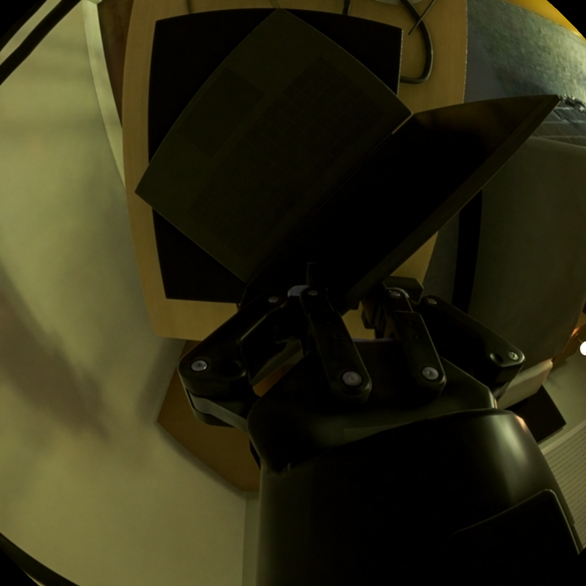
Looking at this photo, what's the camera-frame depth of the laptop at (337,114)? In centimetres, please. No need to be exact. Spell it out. Twenty-seven centimetres
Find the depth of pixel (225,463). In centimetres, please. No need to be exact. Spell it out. One hundred twenty-five centimetres
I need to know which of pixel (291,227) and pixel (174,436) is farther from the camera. Pixel (174,436)
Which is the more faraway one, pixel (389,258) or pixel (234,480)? Pixel (234,480)
